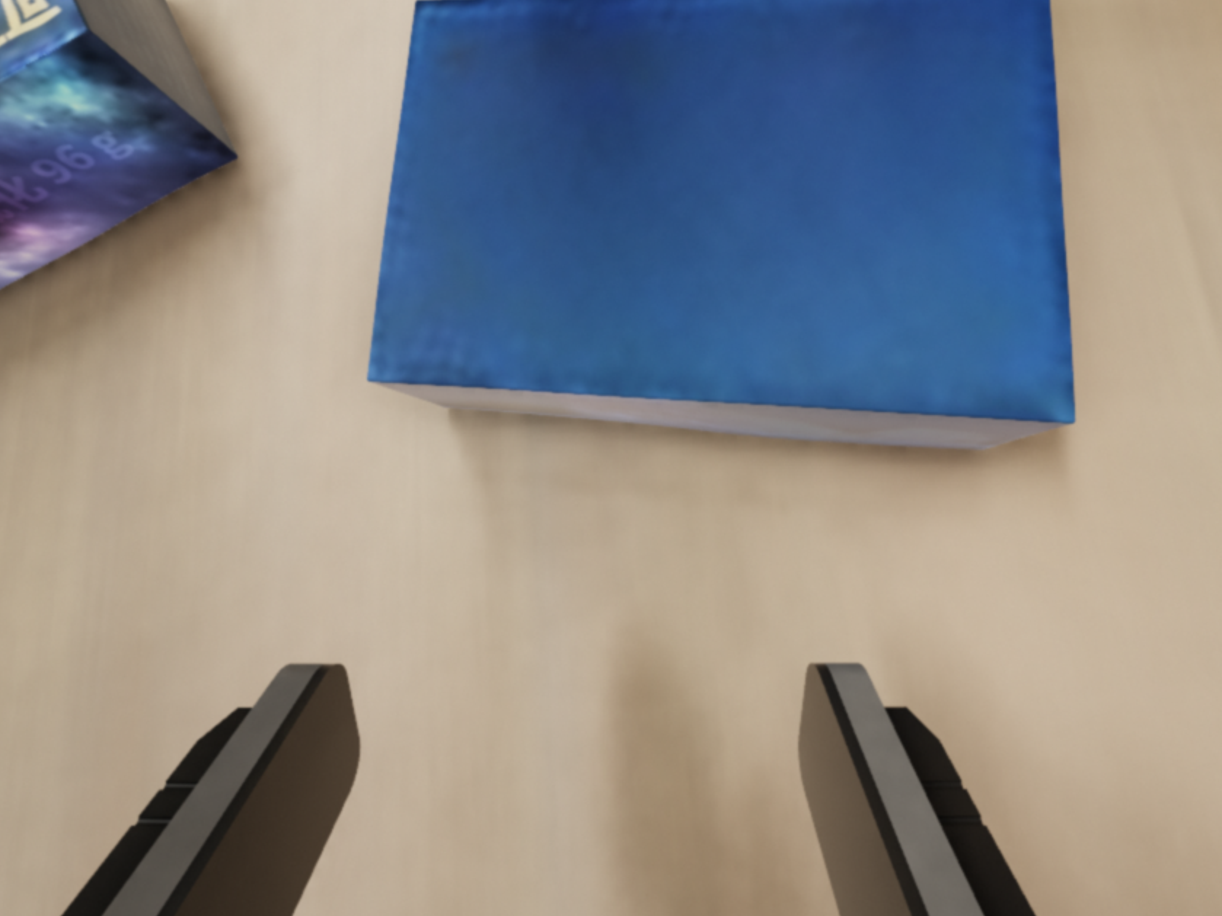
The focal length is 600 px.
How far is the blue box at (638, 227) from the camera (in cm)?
13.7
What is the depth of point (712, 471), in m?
0.167
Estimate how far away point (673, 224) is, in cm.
13.9
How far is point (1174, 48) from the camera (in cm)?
17.3
